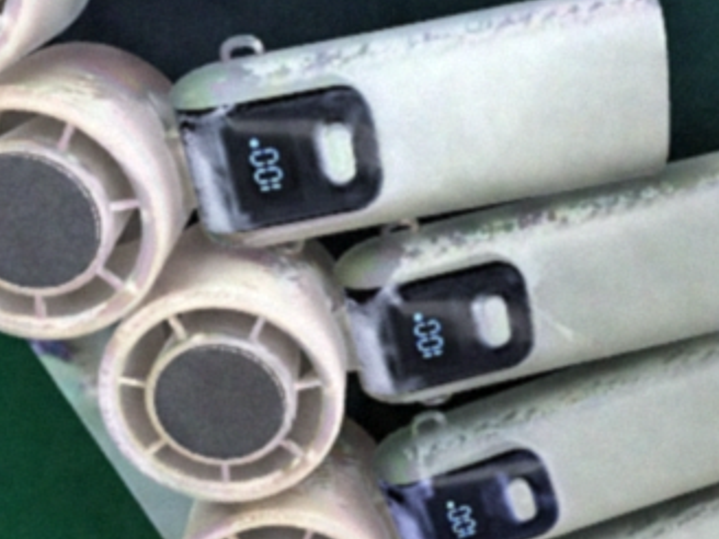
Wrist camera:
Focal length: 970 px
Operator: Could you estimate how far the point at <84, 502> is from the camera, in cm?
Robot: 31 cm
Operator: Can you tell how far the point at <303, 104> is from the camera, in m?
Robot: 0.21 m
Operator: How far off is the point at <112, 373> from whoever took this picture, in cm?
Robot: 22 cm
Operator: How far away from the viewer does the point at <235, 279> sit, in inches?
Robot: 8 in
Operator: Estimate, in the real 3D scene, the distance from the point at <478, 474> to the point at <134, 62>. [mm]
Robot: 130 mm
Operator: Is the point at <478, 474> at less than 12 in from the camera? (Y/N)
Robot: Y
